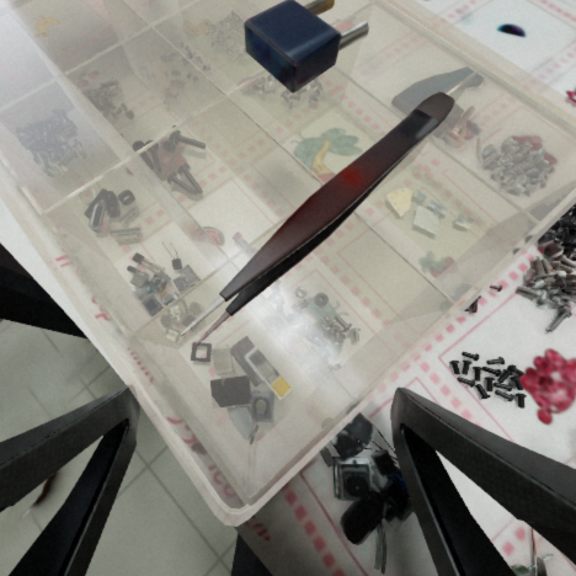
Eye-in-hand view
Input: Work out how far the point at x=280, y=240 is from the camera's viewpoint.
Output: 6.7 centimeters.
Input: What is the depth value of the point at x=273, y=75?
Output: 10.4 centimeters.
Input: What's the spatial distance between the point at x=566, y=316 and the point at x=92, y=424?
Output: 19.7 centimeters.
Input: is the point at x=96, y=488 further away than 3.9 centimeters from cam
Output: Yes.
